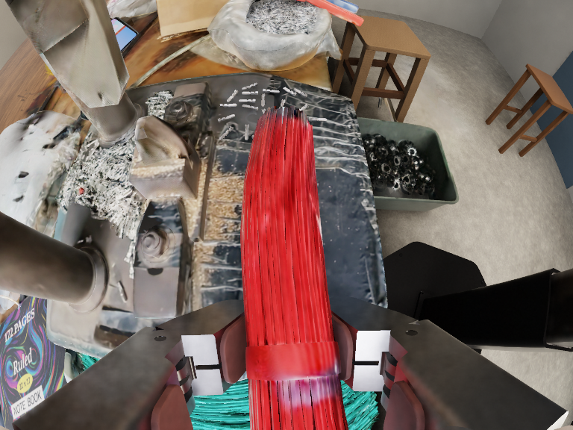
How much farther from the camera is the point at 389,239 than the crimping die @ 186,144? Tell me briefly.
Answer:
969 mm, approximately.
How much farther from the camera is the point at 429,180 than the point at 174,7? Tell me briefly.
Answer:
776 mm, approximately.
Camera distance of the wooden stool @ 556,93? Tell me briefly.
Answer:
Depth: 831 mm.
What distance is the point at 450,217 from the camera at? Tell me briefly.
Answer:
Close to 1170 mm.
Depth of the point at 233,207 from the viewer? Answer in a sentence.
Answer:
The camera is 199 mm from the point at 233,207.
What's the length of the vector from the wooden stool @ 556,93 to the crimping die @ 186,144? Answer in a sentence.
Answer:
They're about 1916 mm apart.
How far is the point at 104,118 from where the picture was taken? Answer in a sentence.
Answer:
Its depth is about 193 mm.
